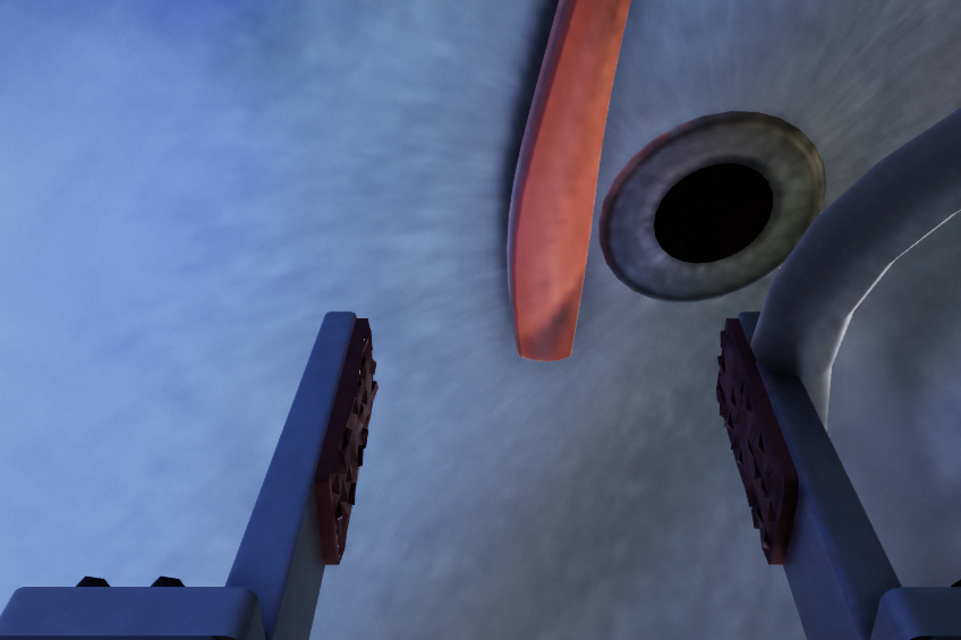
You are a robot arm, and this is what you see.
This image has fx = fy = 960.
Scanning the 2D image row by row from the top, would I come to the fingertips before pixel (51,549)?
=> Yes.
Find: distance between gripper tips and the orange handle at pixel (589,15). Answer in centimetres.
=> Distance from the claw tips to the orange handle at pixel (589,15) is estimated at 7.3 cm.
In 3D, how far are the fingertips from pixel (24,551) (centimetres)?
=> Right now, pixel (24,551) is 14.1 cm from the gripper tips.
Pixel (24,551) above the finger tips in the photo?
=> No.
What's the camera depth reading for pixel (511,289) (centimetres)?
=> The depth of pixel (511,289) is 24.8 cm.
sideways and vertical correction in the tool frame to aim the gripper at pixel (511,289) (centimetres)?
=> In the gripper's frame, pointing the fingers straight at pixel (511,289) calls for a shift of 0.6 cm left and 3.2 cm down.
